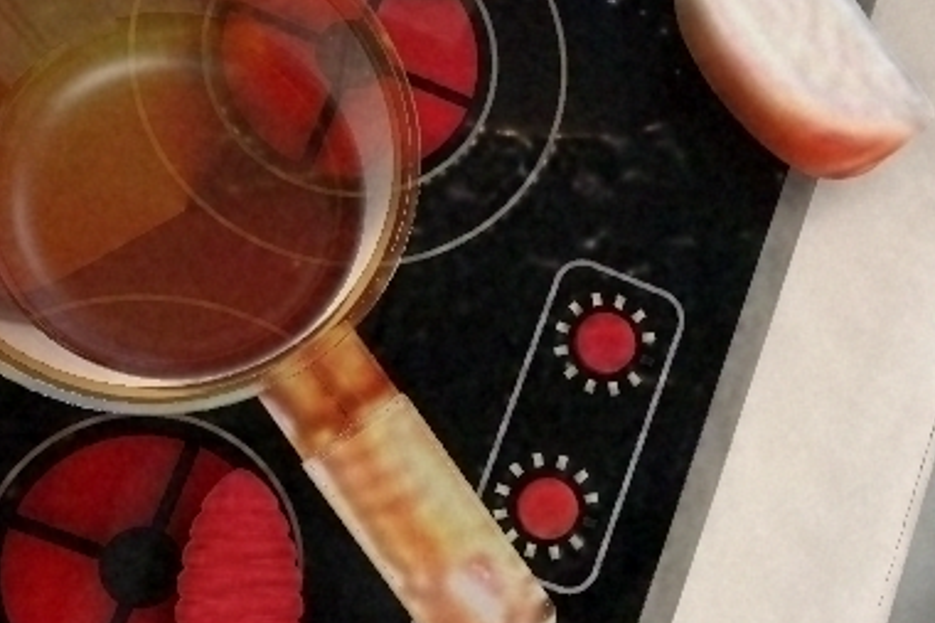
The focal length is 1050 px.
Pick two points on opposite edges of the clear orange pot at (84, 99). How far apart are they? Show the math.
Actual size ≈ 7.3 cm
Opposite edges: (166, 413), (400, 59)
Size in pixels = √((400 - 166)² + (413 - 59)²) = 424 px
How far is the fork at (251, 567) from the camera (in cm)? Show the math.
Actual size ≈ 2.0 cm
Opposite edges: (184, 567), (297, 567)
Size in pixels = 297 - 184 = 113 px
Depth = focal length × actual size / size in pixels = 1050 × 2.0 / 113 = 18.6 cm
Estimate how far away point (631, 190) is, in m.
0.227
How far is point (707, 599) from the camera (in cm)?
22.3
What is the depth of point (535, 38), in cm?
22.7
